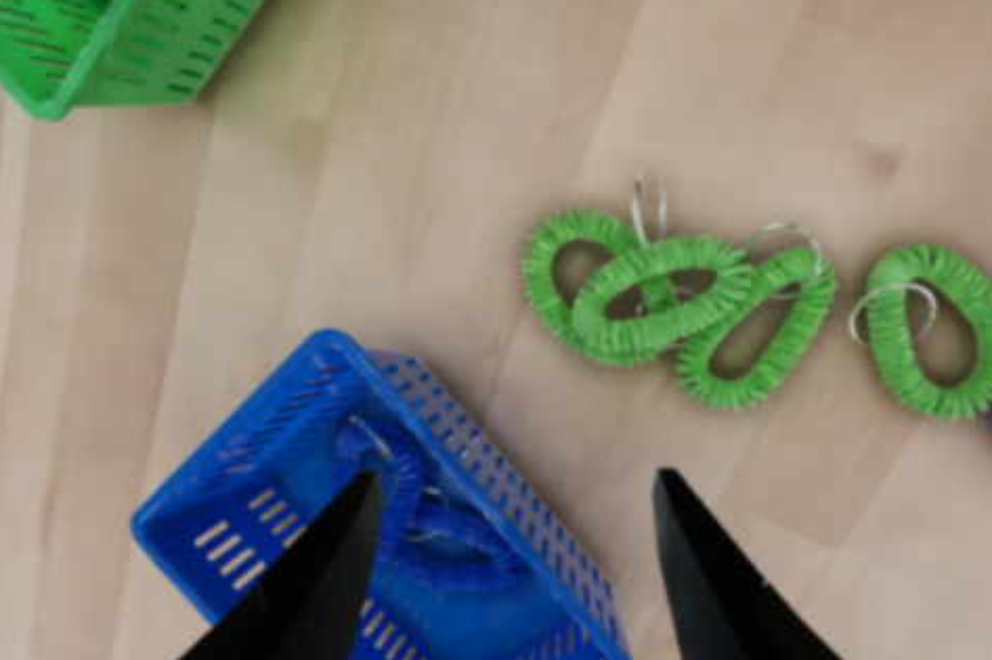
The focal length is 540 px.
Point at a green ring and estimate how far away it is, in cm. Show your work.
Position in the image: (892, 321)
Endpoints: (883, 258), (989, 399)
Apparent span = √((989 − 883)² + (399 − 258)²) = 176 px
True span ≈ 5.6 cm
Depth = focal length × true span ÷ apparent span = 540 × 5.6 ÷ 176 = 17.2 cm
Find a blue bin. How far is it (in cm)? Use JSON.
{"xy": [454, 447], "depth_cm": 17.5}
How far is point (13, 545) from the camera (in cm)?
28.5
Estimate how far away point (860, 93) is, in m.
0.170
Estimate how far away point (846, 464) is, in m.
0.196
